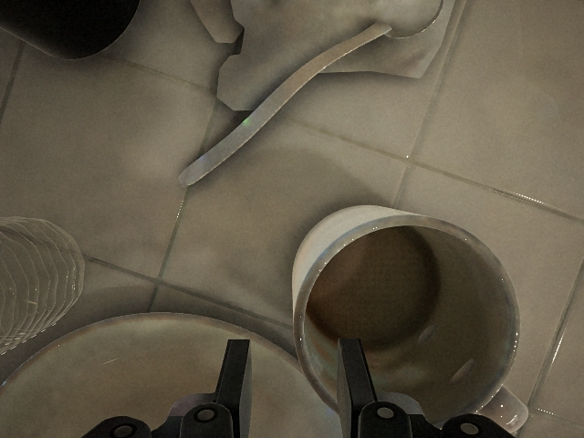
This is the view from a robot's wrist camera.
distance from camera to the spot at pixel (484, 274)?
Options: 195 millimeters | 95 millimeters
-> 195 millimeters
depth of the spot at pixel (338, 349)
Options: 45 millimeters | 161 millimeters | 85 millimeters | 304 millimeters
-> 161 millimeters
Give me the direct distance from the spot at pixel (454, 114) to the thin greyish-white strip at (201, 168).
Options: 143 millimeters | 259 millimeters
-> 143 millimeters
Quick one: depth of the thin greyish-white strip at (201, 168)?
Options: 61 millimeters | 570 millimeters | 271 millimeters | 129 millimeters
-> 271 millimeters
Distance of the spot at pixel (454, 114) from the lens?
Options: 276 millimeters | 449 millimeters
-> 276 millimeters
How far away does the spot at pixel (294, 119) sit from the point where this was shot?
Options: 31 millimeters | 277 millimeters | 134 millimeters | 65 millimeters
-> 277 millimeters
